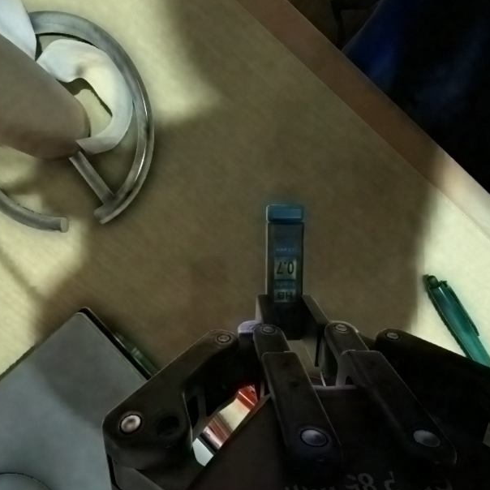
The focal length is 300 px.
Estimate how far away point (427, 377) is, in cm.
11.2
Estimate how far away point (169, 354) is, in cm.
22.8
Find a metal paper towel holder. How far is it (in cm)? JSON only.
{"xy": [128, 189], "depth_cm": 19.8}
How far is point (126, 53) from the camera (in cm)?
18.7
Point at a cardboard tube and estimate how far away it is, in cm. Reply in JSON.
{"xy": [18, 104], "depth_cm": 13.2}
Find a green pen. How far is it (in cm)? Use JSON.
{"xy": [445, 300], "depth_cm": 20.0}
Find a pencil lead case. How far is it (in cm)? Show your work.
Location: (278, 264)
Edge pixels: (266, 272), (303, 272)
Size in the image = 303 - 266 = 37 px
Physical size ≈ 2.0 cm
Depth = focal length * physical size / size in the image = 300 * 2.0 / 37 = 16.2 cm
